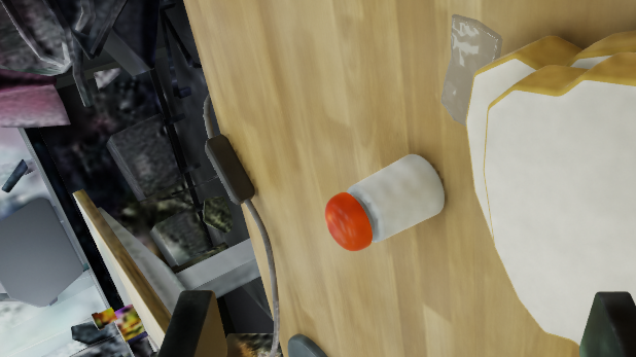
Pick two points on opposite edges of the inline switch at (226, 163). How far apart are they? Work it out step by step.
Real size ≈ 6.5 cm
Edge pixels: (212, 137), (246, 199)
Apparent size = sqrt((246 - 212)^2 + (199 - 137)^2) = 71 px
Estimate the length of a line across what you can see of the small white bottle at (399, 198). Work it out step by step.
Real size ≈ 3.2 cm
Edge pixels: (384, 167), (413, 225)
Apparent size = sqrt((413 - 384)^2 + (225 - 167)^2) = 65 px
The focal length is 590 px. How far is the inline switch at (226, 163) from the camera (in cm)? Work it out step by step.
Depth = focal length * real size / apparent size = 590 * 6.5 / 71 = 54.0 cm
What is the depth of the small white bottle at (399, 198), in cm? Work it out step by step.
Depth = focal length * real size / apparent size = 590 * 3.2 / 65 = 29.0 cm
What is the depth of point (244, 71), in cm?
44.5
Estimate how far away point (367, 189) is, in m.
0.282
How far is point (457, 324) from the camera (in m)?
0.344
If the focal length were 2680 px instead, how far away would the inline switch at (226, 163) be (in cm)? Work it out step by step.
Depth = focal length * real size / apparent size = 2680 * 6.5 / 71 = 245.4 cm
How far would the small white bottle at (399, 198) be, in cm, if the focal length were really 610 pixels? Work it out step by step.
Depth = focal length * real size / apparent size = 610 * 3.2 / 65 = 30.0 cm
